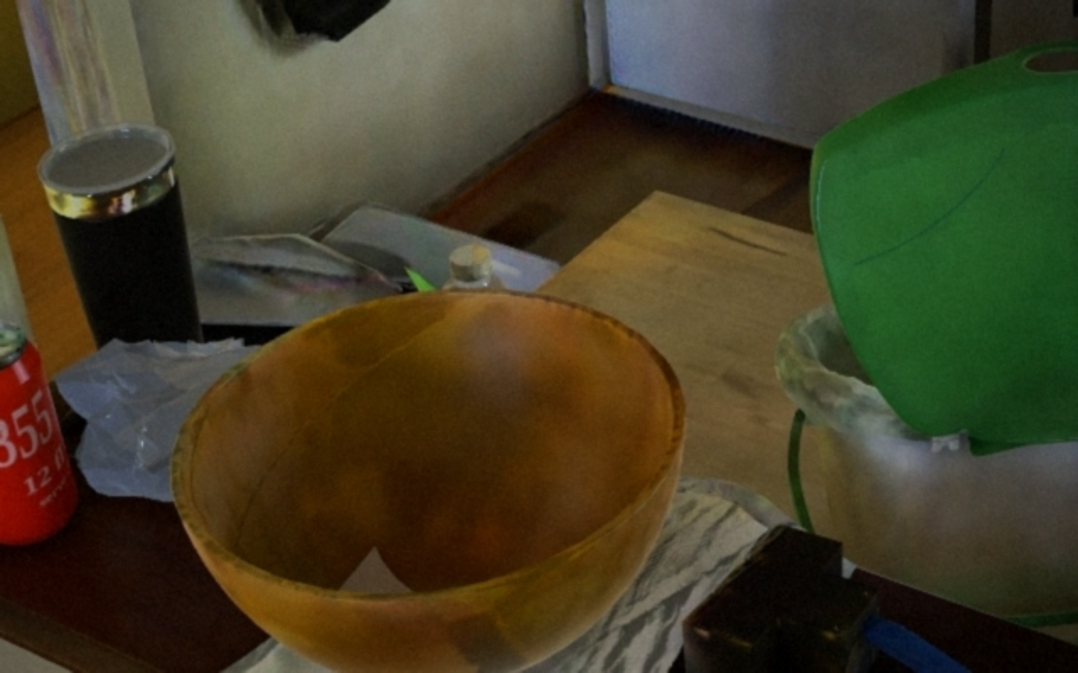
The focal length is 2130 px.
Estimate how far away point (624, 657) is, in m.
1.172
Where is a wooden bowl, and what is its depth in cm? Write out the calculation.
Pixel: (421, 556)
Edge pixels: (170, 480), (676, 480)
Size in pixels = 676 - 170 = 506 px
Real size ~ 27.5 cm
Distance = focal length * real size / size in pixels = 2130 * 27.5 / 506 = 115.8 cm
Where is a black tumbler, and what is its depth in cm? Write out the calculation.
Pixel: (135, 261)
Edge pixels: (72, 275), (188, 249)
Size in pixels = sqrt((188 - 72)**2 + (275 - 249)**2) = 119 px
Real size ~ 7.5 cm
Distance = focal length * real size / size in pixels = 2130 * 7.5 / 119 = 134.2 cm
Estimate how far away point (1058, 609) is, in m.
1.339
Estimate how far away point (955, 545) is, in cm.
129.1
